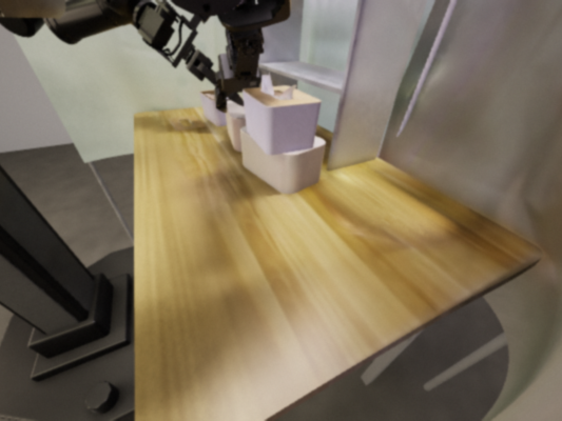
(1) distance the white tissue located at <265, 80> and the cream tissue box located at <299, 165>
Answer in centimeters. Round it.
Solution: 16cm.
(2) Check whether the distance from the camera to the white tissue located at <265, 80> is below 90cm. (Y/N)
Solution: Y.
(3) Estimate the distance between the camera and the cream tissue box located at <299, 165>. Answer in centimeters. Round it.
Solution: 43cm.
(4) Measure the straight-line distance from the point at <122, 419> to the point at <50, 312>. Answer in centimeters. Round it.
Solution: 31cm.
